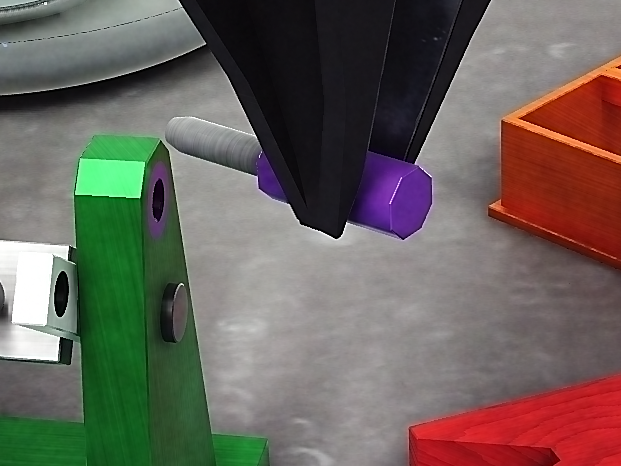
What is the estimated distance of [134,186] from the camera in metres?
0.461

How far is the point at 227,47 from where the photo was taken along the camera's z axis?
1.279 feet

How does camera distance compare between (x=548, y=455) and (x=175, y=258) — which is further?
(x=548, y=455)

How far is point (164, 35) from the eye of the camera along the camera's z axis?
2.514 ft

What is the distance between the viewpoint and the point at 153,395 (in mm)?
480

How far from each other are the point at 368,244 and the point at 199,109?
12.2cm

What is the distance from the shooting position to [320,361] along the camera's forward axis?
2.030 ft

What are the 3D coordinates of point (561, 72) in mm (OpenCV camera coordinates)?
(95, -61, 786)

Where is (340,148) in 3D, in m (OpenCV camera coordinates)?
(0.006, -0.016, 0.390)

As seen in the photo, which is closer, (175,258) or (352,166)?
(352,166)

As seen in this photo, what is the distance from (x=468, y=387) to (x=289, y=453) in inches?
2.35

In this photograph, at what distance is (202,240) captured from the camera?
0.685 m

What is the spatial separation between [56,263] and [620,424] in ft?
0.568

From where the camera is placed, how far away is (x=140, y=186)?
461 mm

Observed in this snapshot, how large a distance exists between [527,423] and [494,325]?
8.1cm

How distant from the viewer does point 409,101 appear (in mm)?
409

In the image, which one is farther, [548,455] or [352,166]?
[548,455]
